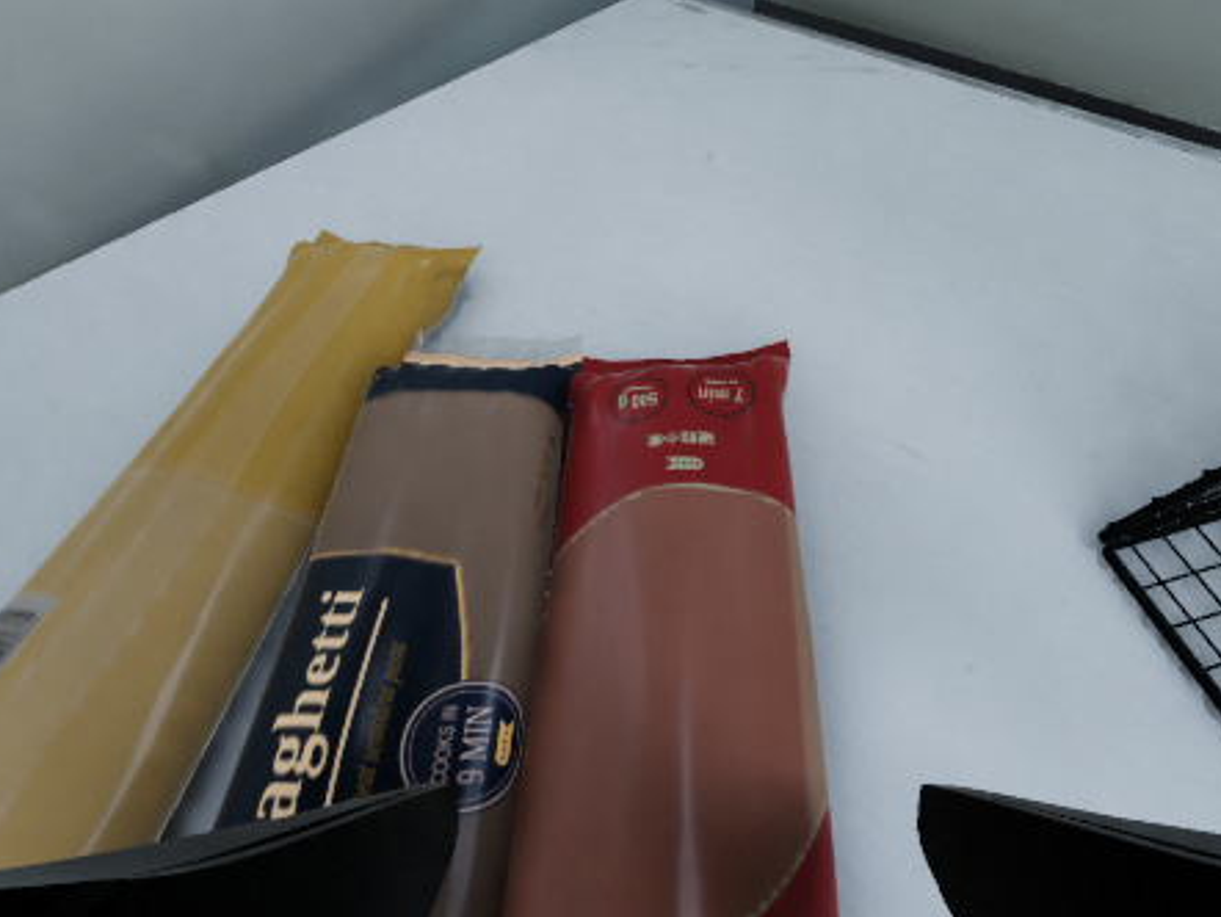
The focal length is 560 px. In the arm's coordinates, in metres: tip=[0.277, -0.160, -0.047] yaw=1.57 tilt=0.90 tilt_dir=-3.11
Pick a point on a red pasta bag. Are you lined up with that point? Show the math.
Red pasta bag: at (680, 556)
Going straight down, the gripper lands at: (686, 787)
Gap right in the picture ≈ 0.000 m
Gap up in the picture ≈ 0.058 m
Picture right, in the arm's axes = (cos(yaw), sin(yaw)) = (cos(1.57), sin(1.57)) = (0.001, 1.000)
Picture up, in the arm's axes = (-sin(yaw), cos(yaw)) = (-1.000, 0.001)
Move = gap right * picture right + gap up * picture up = 0.000 * (0.001, 1.000) + 0.058 * (-1.000, 0.001) = (-0.058, 0.000) m
Target = tip + move = (0.277, -0.160) + (-0.058, 0.000) = (0.219, -0.160) m
Length of the move = sqrt((-0.058)^2 + 0.000^2) = 0.058 m
Lined up (within 0.02 m)? 0.058 >= 0.02, so no
